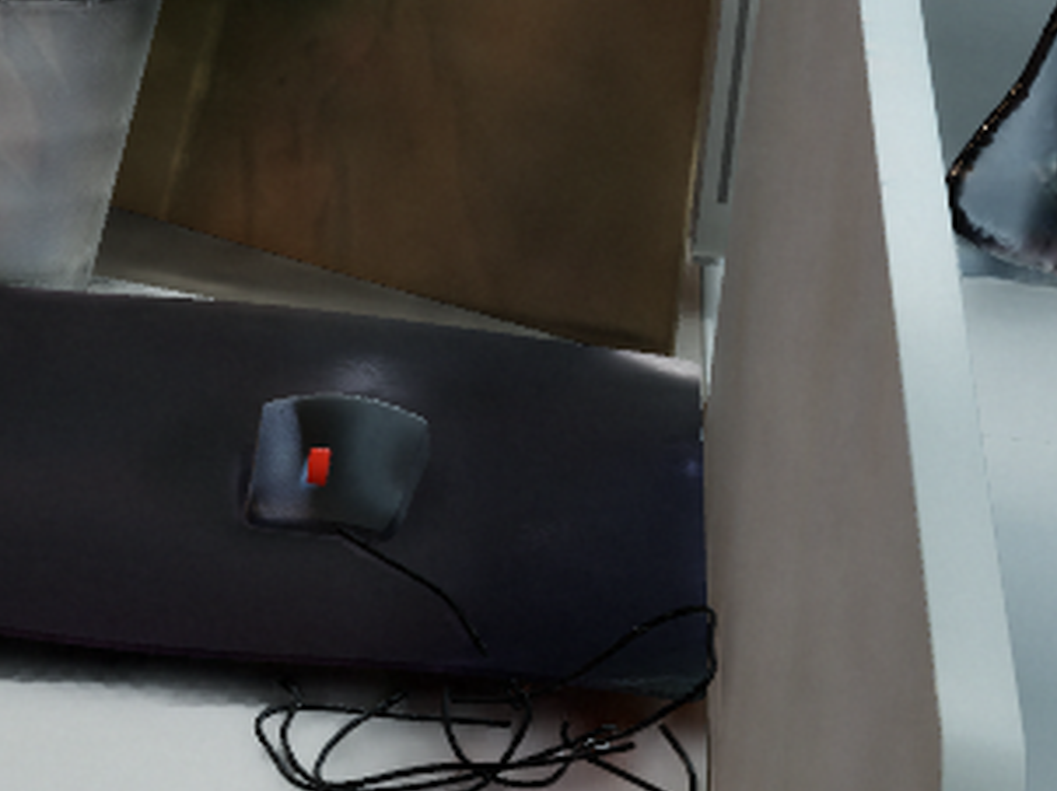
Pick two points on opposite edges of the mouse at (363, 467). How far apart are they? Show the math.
True span ≈ 6.1 cm
Opposite edges: (255, 455), (423, 475)
Span in the image = √((423 - 255)² + (475 - 455)²) = 169 px
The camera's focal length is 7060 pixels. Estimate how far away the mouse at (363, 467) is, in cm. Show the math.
Depth = focal length · true span / span in the image = 7060 · 6.1 / 169 = 254.8 cm
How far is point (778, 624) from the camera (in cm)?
206.6
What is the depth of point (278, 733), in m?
2.38
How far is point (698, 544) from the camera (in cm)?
254.9
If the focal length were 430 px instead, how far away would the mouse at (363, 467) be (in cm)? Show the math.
Depth = focal length · true span / span in the image = 430 · 6.1 / 169 = 15.5 cm
